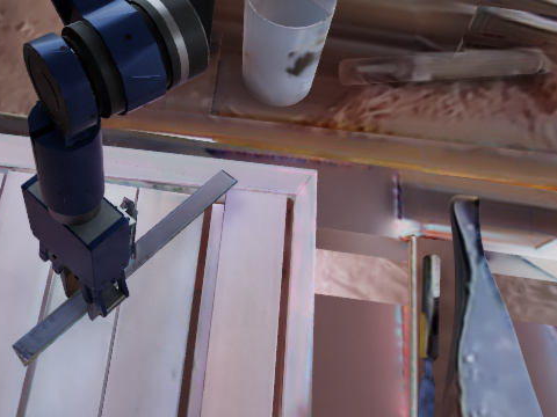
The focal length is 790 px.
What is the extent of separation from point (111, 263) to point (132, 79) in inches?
8.42

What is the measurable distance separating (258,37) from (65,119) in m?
0.659

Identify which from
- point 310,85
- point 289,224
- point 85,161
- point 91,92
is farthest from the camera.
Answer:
point 310,85

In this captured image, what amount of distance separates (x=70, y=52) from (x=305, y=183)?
49.6cm

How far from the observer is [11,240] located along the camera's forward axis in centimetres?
84.8

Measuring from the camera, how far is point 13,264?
2.737 ft

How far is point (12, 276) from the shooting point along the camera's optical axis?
827 mm

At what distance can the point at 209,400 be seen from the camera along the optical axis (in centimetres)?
76.3

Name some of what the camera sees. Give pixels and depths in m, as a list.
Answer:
- combination square (140, 248): 0.813 m
- translucent bottle (468, 65): 1.296 m
- pale wooden board (252, 346): 0.795 m

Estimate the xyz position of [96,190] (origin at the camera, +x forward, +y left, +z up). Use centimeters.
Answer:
(57.6, 13.3, 1.3)

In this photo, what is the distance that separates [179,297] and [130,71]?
408mm

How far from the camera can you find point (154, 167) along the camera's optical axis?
0.920 meters

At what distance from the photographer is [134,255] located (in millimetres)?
808

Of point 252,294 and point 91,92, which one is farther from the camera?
point 252,294

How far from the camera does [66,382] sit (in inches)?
30.68

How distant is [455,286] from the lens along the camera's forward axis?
38.73 inches

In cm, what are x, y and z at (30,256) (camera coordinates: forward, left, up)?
(84.2, 26.6, -5.2)

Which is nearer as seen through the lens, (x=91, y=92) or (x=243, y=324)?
(x=91, y=92)
